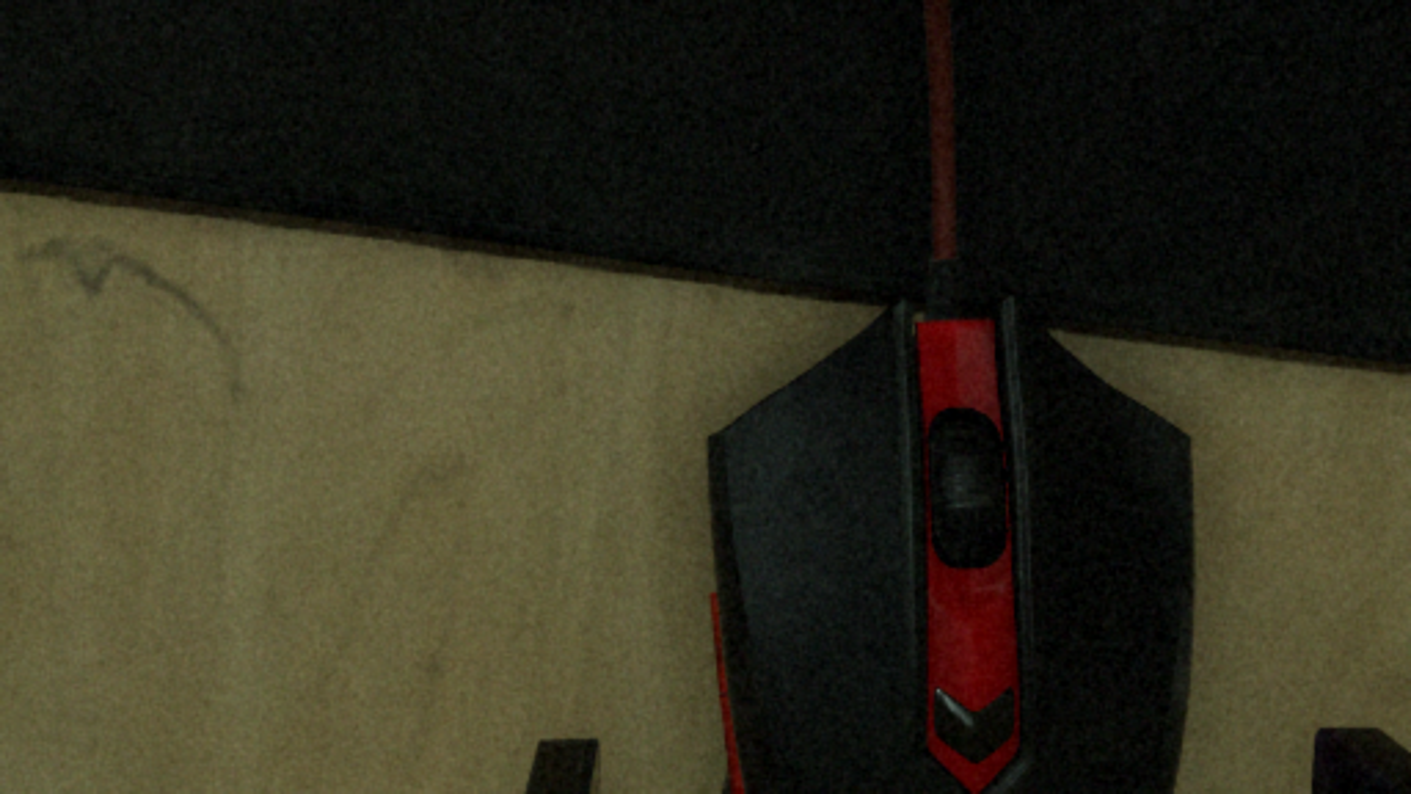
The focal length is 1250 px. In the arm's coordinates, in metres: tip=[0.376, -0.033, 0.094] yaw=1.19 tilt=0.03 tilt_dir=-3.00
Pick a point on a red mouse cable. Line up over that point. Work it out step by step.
Red mouse cable: pixel (938, 86)
Spot straight below the gripper: (900, 671)
Error right in the image ≈ 0.002 m
Error up in the image ≈ 0.088 m
Image right, in the arm's axes = (cos(yaw), sin(yaw)) = (cos(1.19), sin(1.19)) = (0.372, 0.928)
Image up, in the arm's axes = (-sin(yaw), cos(yaw)) = (-0.928, 0.372)
Move = error right · image right + error up · image up = 0.002 · (0.372, 0.928) + 0.088 · (-0.928, 0.372) = (-0.081, 0.035) m
Target = tip + move = (0.376, -0.033) + (-0.081, 0.035) = (0.295, 0.002) m
Length of the move = √((-0.081)² + 0.035²) = 0.088 m
Lined up before moving (within 0.02 m)? 0.088 ≥ 0.02, so no
